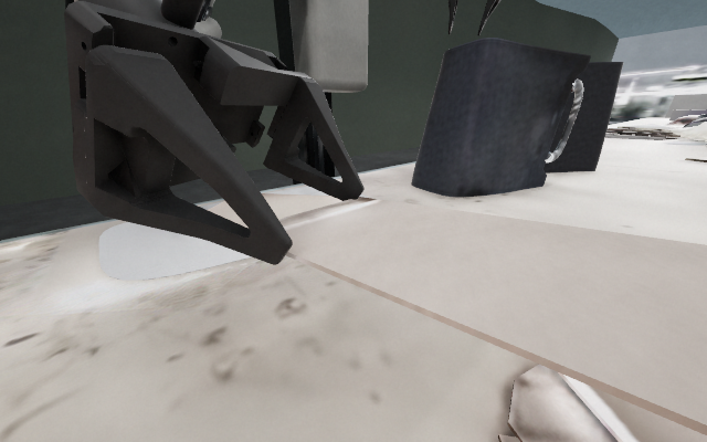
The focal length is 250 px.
Operator: The black bag seen at (507, 82) or the beige panel seen at (640, 329): which one is nearer the camera?
Robot: The beige panel.
Operator: how far away is the surface at (138, 161) from the camera in this shot
Give it in centimeters.
Robot: 9.5 centimetres.
Operator: Straight-line distance, the black bag seen at (507, 82) to the beige panel seen at (640, 329), in centimeters?
Robot: 40.8 centimetres.
Operator: How far away from the viewer does the surface at (605, 98) sit, in centimeters?
Robot: 52.8 centimetres.
Operator: What's the distance from my viewpoint to the surface at (130, 275), in centimeters?
Robot: 22.4 centimetres.
Operator: From this vantage point, how far off is the surface at (228, 243), in centimeters?
Robot: 10.3 centimetres.
Operator: Length of the straight line joining the surface at (138, 161) and the surface at (228, 243), in centimeters?
Robot: 4.4 centimetres.
Operator: Does the surface at (595, 64) appear closer to the camera than the surface at (618, 246) in this picture?
Robot: Nope.
